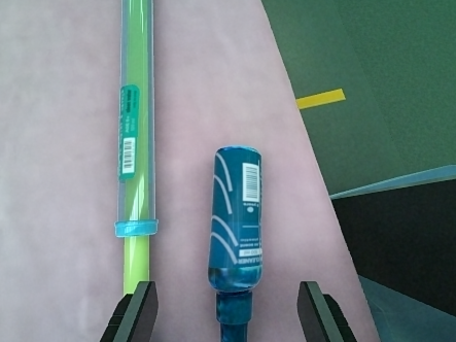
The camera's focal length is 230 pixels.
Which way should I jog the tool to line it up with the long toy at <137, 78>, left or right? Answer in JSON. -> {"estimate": "left"}
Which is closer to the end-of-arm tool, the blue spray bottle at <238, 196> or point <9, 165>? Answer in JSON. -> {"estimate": "blue spray bottle at <238, 196>"}
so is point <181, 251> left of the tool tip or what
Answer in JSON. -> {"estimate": true}
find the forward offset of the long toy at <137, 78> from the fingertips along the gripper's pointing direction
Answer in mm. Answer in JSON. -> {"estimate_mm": 124}
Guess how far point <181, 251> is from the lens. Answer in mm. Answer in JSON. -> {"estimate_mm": 197}
